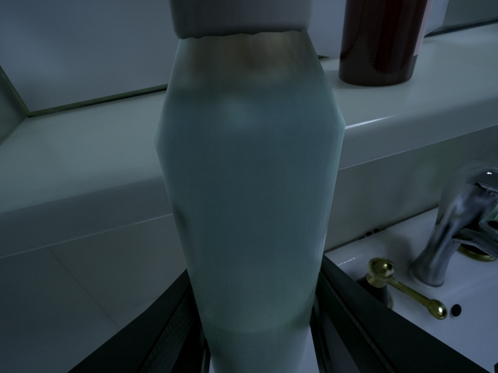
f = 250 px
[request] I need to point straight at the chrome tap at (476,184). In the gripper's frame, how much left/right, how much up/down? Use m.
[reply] Right by 0.250 meters / down by 0.055 meters.
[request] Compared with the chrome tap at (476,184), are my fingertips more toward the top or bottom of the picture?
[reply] Bottom.
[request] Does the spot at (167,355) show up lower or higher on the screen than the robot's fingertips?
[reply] Lower.
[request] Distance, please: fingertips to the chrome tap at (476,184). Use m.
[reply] 0.310 meters.
